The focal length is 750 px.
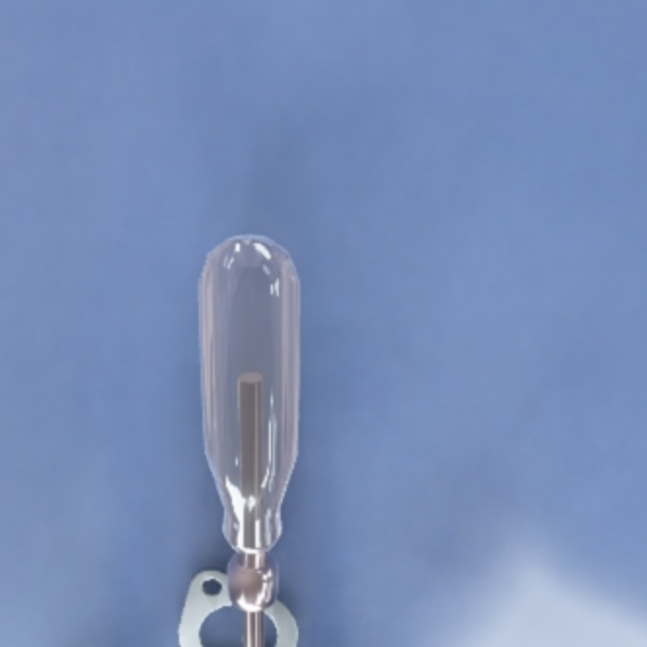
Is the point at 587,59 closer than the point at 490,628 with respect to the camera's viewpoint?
Yes

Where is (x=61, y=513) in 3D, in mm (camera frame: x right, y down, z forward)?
(-43, 31, 121)

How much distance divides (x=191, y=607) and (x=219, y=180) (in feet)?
0.241

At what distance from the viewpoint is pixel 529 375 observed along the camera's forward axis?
117mm

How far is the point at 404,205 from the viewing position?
106mm

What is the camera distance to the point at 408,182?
10.5 cm

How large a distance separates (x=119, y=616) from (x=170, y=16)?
9.9 cm

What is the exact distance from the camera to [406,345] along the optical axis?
0.114 m

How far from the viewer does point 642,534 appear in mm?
130

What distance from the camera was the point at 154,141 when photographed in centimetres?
10.0

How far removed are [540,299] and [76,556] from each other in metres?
0.086

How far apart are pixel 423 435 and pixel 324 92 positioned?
0.179 ft

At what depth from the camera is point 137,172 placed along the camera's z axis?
0.334ft

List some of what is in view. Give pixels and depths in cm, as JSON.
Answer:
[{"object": "small screwdriver", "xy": [260, 437], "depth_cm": 10.3}]

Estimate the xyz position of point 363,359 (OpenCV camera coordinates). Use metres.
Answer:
(0.006, 0.005, 0.114)

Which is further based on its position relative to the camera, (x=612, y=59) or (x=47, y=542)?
(x=47, y=542)

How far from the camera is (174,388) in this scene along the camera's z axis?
114 millimetres

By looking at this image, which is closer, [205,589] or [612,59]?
[612,59]
